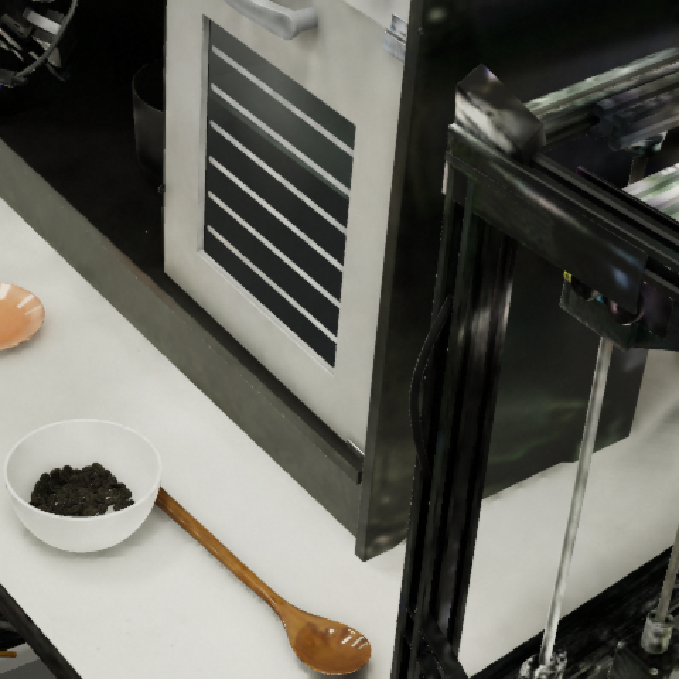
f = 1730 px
the white bowl span across: 11 centimetres
the white bowl depth from viewpoint: 133 centimetres
